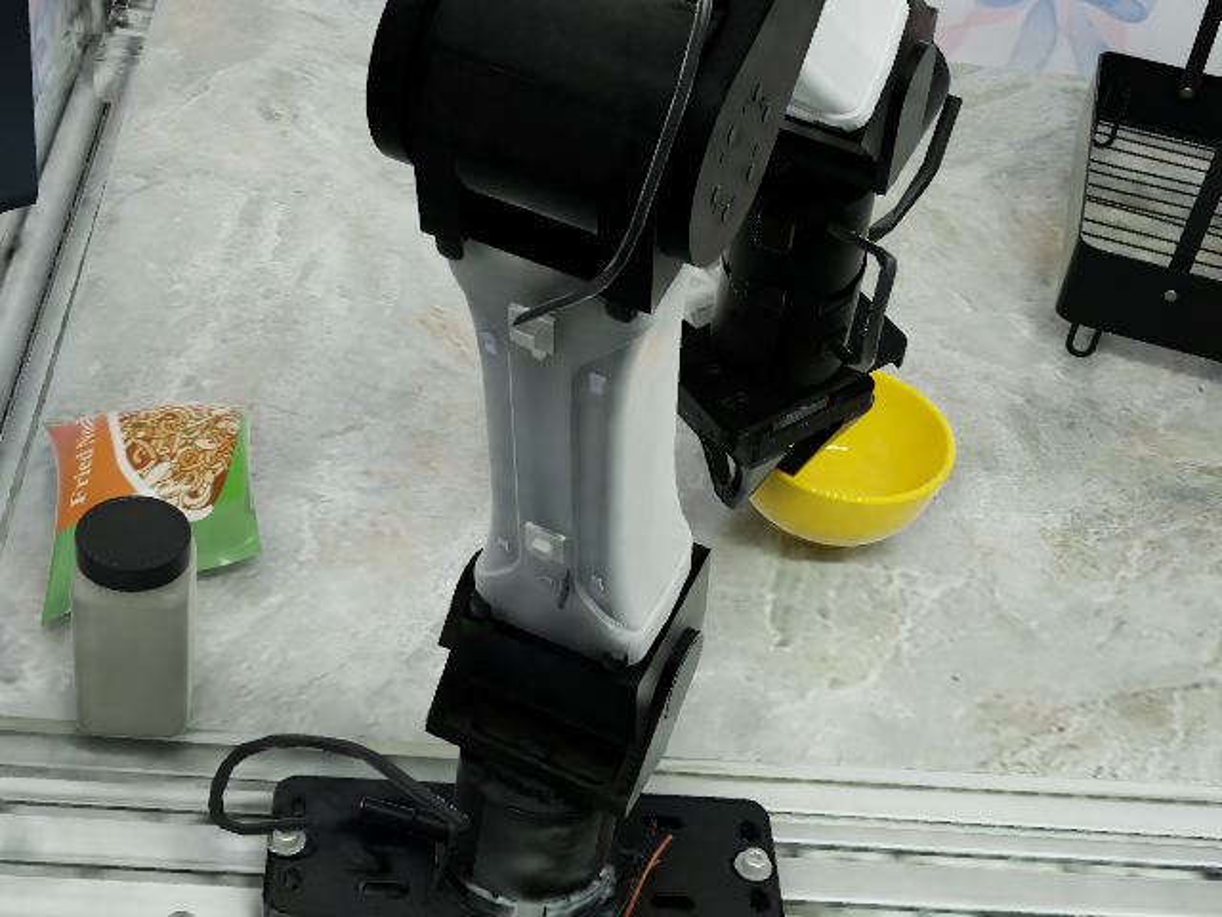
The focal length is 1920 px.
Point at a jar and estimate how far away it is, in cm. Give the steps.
Position in the image: (149, 648)
Edges: (73, 639), (194, 639)
Size in the image = 194 − 73 = 121 px
Actual size ≈ 4.8 cm
Distance from the camera = focal length × actual size ÷ size in the image = 1920 × 4.8 ÷ 121 = 76.2 cm
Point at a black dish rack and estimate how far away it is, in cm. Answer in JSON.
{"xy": [1102, 302], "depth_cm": 109.7}
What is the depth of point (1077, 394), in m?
1.09
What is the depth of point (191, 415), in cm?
87.9
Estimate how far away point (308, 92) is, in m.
1.24
